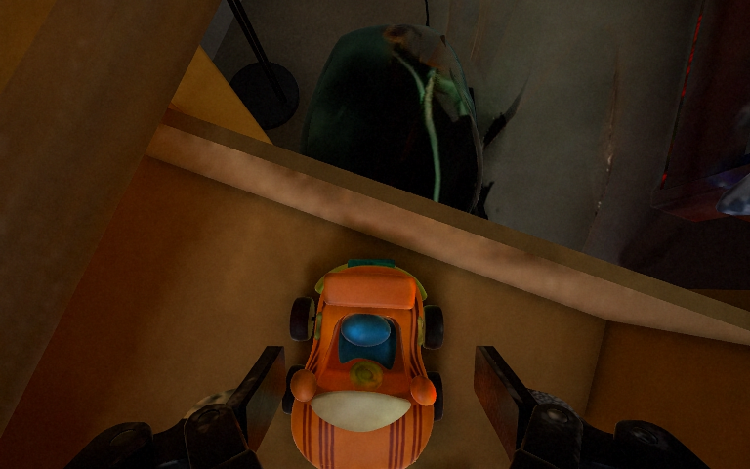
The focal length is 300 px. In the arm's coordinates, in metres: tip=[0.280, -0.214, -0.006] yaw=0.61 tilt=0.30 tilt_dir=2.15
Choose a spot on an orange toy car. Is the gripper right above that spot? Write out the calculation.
Orange toy car: pixel (369, 308)
Where the gripper would land: (378, 341)
Gap right in the image ~ -0.005 m
Gap up in the image ~ 0.017 m
Image right, in the arm's axes = (cos(yaw), sin(yaw)) = (cos(0.61), sin(0.61)) = (0.820, 0.573)
Image up, in the arm's axes = (-sin(yaw), cos(yaw)) = (-0.573, 0.820)
Move = gap right * image right + gap up * image up = -0.005 * (0.820, 0.573) + 0.017 * (-0.573, 0.820) = (-0.014, 0.011) m
Goal = tip + move = (0.280, -0.214) + (-0.014, 0.011) = (0.266, -0.203) m
Length of the move = sqrt((-0.014)**2 + 0.011**2) = 0.018 m
Lined up (within 0.02 m)? 0.018 < 0.02, so yes
